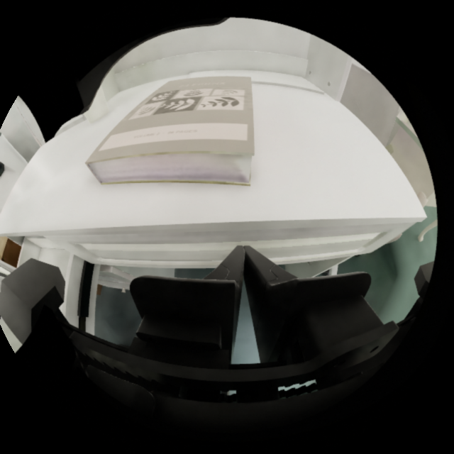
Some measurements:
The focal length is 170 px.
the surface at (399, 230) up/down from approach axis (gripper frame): Down 1.3 cm.
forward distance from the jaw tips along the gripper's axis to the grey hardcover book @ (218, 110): 8.9 cm.
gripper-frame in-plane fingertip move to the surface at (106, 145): Left 14.3 cm, up 9.0 cm.
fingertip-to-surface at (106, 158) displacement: Left 12.6 cm, up 7.3 cm, forward 3.8 cm.
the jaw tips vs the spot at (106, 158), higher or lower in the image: Lower.
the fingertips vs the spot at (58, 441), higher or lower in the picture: Higher.
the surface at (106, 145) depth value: 13.7 cm.
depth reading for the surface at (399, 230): 18.0 cm.
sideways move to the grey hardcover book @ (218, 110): Left 2.2 cm.
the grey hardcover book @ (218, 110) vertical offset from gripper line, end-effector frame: Up 12.0 cm.
